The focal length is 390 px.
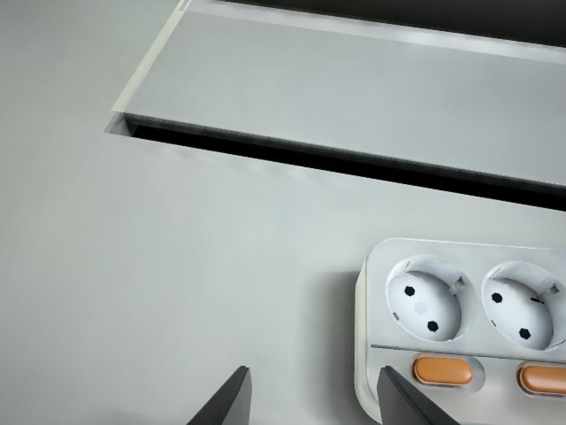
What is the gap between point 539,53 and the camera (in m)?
0.315

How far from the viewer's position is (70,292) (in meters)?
0.216

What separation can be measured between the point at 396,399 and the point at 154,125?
25.5cm

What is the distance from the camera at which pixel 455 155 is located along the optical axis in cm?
26.1

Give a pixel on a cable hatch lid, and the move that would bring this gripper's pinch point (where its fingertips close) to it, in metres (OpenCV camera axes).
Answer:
(517,106), offset (0.165, -0.125, 0.171)

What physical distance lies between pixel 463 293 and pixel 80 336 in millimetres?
190

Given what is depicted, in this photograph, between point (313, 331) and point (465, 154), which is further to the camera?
point (465, 154)

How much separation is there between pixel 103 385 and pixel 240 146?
0.882ft

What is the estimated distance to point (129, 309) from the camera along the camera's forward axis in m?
0.211

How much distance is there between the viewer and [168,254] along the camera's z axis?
0.745 ft

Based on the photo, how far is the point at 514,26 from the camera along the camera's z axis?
0.333m

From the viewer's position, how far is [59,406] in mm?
187

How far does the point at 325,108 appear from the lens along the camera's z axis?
0.285m

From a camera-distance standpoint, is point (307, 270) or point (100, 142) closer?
point (307, 270)

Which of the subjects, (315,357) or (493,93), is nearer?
(315,357)

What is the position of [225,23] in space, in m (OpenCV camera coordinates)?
(-0.050, -0.163, 0.340)

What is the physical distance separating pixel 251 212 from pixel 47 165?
0.140 metres

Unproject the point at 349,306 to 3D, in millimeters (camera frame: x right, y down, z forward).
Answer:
(36, 51, 209)
